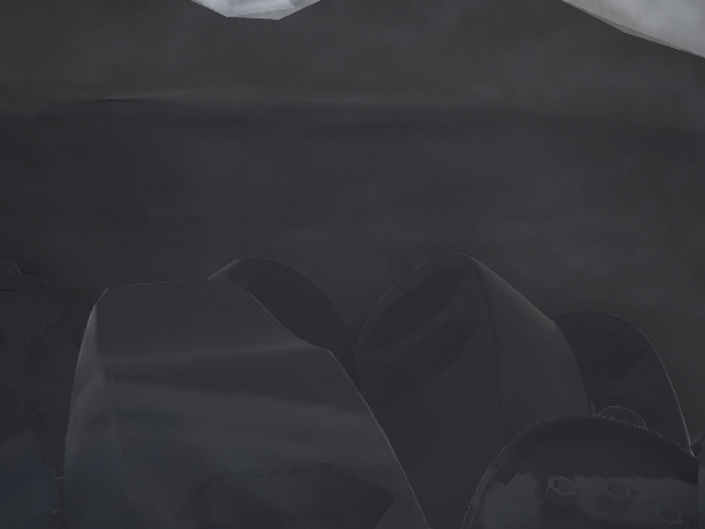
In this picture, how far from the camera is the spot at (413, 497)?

~35.9 cm

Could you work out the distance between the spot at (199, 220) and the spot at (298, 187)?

~3.0 cm

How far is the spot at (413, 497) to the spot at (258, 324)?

~5.7 cm

